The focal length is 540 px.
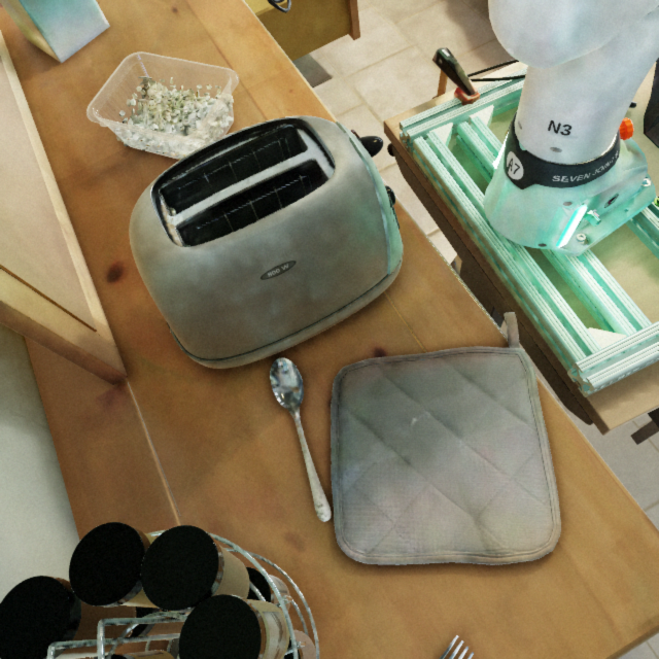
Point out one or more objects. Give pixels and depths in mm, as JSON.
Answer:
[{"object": "silver spoon", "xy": [287, 389], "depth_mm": 592}, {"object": "spice rack", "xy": [163, 615], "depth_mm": 351}, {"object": "toaster", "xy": [266, 251], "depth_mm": 473}, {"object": "grey pot holder", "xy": [455, 446], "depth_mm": 534}]

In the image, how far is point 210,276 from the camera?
1.561 feet

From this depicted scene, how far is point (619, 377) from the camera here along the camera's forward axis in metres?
0.657

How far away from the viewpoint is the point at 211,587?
11.60 inches

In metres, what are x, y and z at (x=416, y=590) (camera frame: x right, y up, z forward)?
(0.080, -0.239, 0.493)

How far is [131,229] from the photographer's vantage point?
497 millimetres

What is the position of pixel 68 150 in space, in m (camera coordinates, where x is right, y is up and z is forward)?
(-0.390, 0.267, 0.806)

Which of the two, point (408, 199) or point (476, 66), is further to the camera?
point (476, 66)

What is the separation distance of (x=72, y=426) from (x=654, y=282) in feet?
2.505

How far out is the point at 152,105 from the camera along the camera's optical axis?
77.0 cm

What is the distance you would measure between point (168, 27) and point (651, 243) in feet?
2.708

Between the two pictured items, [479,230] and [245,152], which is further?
[479,230]

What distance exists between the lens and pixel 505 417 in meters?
0.539

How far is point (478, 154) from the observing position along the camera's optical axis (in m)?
0.830

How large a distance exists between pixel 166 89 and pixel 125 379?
0.430m

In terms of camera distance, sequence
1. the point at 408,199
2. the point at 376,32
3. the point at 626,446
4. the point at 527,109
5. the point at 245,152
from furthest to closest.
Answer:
the point at 376,32, the point at 408,199, the point at 626,446, the point at 527,109, the point at 245,152

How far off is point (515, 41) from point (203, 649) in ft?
1.568

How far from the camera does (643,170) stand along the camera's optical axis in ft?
2.217
